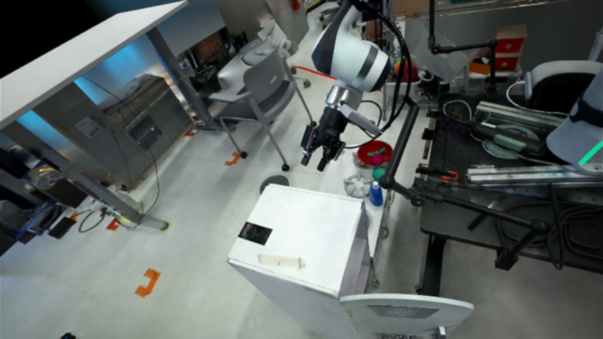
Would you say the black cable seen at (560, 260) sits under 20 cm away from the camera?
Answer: no
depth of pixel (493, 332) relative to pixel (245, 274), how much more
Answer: approximately 36.5 cm
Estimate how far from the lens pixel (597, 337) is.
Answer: approximately 99.0 cm
